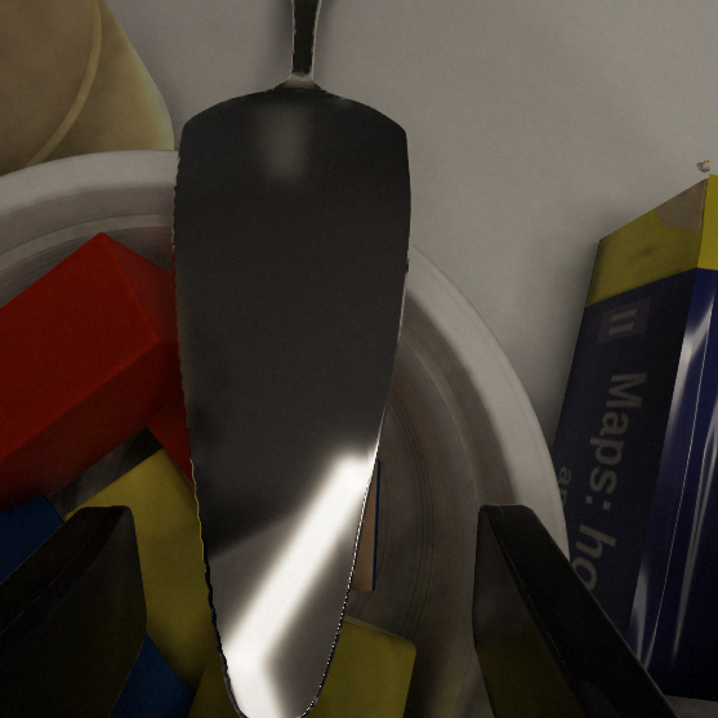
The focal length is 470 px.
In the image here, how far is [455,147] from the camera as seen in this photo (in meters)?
0.158

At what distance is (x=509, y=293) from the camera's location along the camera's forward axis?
5.95 inches

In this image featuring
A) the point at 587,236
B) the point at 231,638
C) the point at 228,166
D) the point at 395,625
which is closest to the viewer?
the point at 231,638

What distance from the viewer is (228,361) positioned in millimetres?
76

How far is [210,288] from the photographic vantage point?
80 millimetres

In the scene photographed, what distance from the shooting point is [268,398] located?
0.075 meters

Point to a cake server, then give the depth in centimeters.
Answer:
[267, 311], 7.9 centimeters

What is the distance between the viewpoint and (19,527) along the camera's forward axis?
9.9 centimetres

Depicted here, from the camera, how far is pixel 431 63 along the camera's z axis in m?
0.162

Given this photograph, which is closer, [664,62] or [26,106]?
[26,106]

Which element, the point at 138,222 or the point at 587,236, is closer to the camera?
the point at 138,222

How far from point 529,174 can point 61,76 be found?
0.136 metres

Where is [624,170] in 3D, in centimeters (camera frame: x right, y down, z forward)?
(9.0, -6.4, 15.7)

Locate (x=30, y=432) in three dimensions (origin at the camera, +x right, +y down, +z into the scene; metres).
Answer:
(-0.060, 0.013, 0.085)

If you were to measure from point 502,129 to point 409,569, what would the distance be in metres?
0.142

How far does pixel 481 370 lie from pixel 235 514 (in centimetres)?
4.8

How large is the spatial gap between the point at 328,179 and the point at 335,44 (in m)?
0.107

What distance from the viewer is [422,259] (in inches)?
3.49

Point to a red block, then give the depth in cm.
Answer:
[29,384], 8.7 cm
